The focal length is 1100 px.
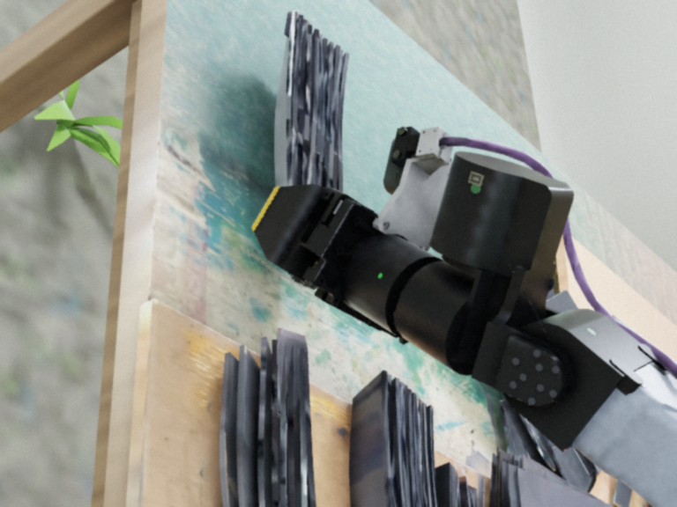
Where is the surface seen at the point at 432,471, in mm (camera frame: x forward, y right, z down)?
(800, 68, 158)

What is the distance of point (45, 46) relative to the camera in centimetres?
105.3

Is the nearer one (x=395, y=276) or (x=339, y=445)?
(x=395, y=276)

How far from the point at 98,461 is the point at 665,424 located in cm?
38.9

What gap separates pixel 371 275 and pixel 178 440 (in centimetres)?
15.8

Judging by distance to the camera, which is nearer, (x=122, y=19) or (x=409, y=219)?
(x=409, y=219)

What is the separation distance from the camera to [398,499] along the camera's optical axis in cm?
75.4

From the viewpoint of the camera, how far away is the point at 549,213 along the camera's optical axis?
2.059 feet

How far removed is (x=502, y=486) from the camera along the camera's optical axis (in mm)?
917

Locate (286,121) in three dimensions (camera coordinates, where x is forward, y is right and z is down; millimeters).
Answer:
(819, -39, -99)

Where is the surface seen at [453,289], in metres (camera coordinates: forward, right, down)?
(0.657, 0.069, 0.021)

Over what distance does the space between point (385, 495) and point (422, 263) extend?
0.551 feet

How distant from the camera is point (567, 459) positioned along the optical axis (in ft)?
3.39

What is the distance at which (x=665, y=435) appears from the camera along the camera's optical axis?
591mm

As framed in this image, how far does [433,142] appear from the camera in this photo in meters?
0.71

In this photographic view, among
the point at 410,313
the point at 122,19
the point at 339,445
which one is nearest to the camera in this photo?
the point at 410,313

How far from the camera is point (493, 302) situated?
2.135 feet

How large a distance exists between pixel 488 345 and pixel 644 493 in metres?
0.12

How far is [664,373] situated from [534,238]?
10.7 centimetres

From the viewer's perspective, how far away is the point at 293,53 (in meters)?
0.88

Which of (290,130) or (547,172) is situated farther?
(290,130)

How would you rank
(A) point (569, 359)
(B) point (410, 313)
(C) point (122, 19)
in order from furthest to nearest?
(C) point (122, 19), (B) point (410, 313), (A) point (569, 359)

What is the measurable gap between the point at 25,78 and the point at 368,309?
1.773 feet
